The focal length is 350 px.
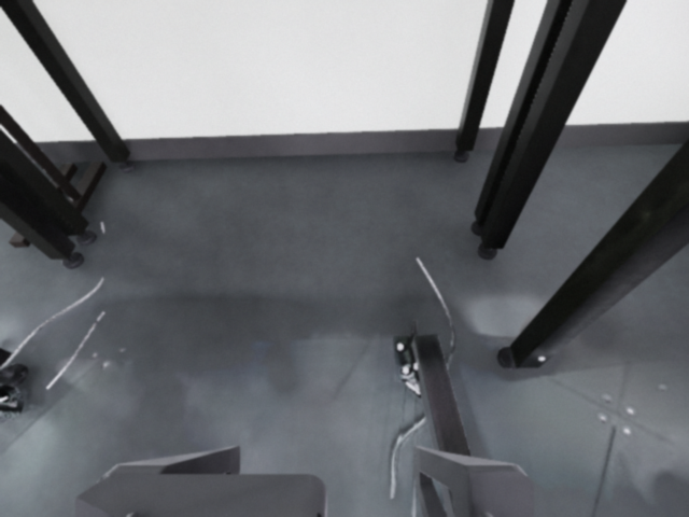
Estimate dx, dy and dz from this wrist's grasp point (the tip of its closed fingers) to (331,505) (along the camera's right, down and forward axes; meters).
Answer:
(-0.015, 0.337, 0.444)

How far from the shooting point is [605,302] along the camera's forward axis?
47.8 cm

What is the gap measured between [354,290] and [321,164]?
0.500 metres

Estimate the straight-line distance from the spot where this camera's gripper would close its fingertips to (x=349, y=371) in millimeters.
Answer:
600

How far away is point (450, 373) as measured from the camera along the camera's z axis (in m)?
0.753

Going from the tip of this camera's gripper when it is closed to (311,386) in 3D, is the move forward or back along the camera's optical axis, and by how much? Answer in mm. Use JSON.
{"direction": "forward", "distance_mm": 567}

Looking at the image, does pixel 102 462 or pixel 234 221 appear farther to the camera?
pixel 234 221

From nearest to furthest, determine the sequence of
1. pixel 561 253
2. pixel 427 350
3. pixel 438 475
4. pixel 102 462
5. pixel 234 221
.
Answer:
pixel 438 475, pixel 427 350, pixel 102 462, pixel 561 253, pixel 234 221

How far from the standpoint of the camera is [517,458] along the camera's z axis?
0.656 metres

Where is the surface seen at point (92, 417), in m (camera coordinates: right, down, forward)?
(-0.524, 0.330, 0.728)

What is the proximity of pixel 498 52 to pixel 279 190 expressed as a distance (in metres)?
0.700

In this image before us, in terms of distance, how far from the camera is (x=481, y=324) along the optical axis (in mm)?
815

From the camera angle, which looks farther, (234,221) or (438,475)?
(234,221)

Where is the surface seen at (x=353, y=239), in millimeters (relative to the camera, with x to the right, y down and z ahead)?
(25, -52, 978)

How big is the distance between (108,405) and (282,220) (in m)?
0.603

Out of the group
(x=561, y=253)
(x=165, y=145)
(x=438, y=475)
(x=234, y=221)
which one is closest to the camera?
(x=438, y=475)

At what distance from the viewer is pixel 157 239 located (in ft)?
3.299

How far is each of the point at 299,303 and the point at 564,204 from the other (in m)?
0.816

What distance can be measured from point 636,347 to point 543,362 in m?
0.275

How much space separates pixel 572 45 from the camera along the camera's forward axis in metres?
0.498

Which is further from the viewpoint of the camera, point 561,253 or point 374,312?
point 561,253

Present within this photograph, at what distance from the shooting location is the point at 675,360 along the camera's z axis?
2.462 feet

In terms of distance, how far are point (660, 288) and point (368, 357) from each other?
73.3cm

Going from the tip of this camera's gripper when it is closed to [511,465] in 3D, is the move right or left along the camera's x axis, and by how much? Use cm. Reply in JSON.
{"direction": "right", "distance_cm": 6.3}

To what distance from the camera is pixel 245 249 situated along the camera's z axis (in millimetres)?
972

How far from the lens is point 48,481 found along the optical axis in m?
0.663

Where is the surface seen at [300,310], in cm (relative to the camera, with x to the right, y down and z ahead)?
(-10.6, 12.7, 85.4)
